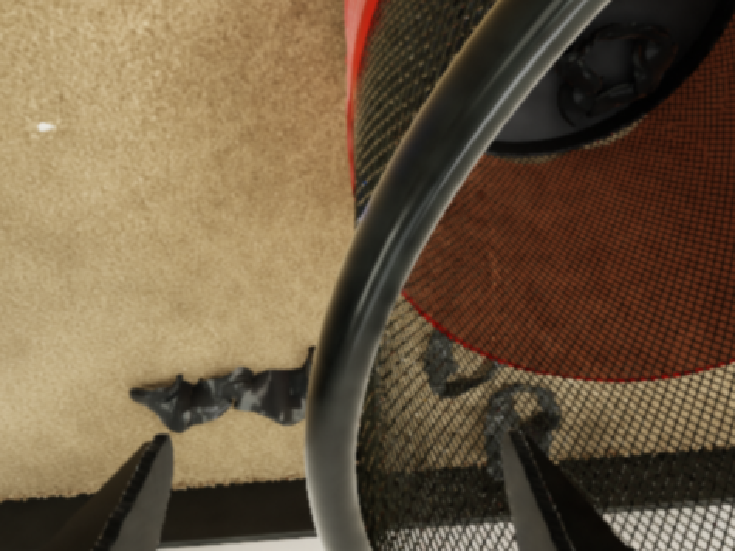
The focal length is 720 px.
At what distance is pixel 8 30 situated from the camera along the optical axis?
32.4 cm

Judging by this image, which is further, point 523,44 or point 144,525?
point 144,525

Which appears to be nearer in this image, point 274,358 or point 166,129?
point 166,129

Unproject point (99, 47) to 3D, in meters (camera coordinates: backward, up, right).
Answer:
(-0.333, 0.106, -0.124)

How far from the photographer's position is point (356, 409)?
0.10 metres

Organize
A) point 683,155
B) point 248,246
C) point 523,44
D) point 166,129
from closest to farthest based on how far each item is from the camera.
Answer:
point 523,44, point 683,155, point 166,129, point 248,246

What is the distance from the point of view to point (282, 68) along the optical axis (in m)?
0.35

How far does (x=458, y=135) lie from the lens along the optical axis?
7.3 cm

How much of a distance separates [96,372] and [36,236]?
107mm

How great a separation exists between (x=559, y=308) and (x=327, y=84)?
0.522 feet

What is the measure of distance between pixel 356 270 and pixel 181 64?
29.0 centimetres

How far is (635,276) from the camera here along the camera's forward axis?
30.5 centimetres

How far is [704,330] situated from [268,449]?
1.092ft

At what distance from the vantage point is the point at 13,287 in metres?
0.41

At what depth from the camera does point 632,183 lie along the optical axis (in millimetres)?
342

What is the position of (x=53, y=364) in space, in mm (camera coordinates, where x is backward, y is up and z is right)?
(-450, -56, -198)

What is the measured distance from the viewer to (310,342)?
460 mm
